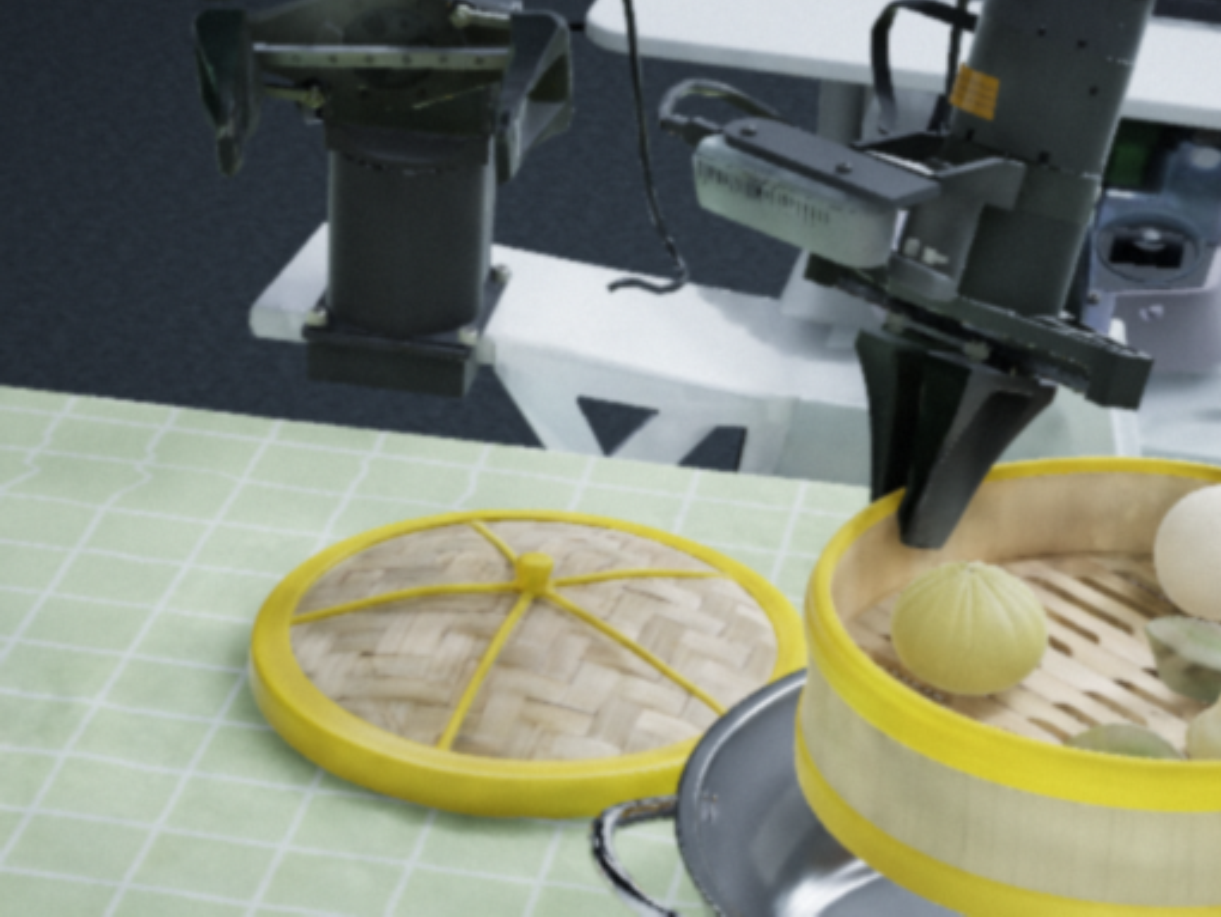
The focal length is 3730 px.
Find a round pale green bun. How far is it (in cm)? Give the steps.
Pixel: (970, 616)
Edges: (890, 627), (1048, 627)
Span in the image = 1048 - 890 = 158 px
True span ~ 5.2 cm
Distance = focal length * true span / span in the image = 3730 * 5.2 / 158 = 122.8 cm
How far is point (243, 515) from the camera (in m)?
1.592
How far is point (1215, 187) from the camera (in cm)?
194.9
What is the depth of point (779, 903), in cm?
133.7
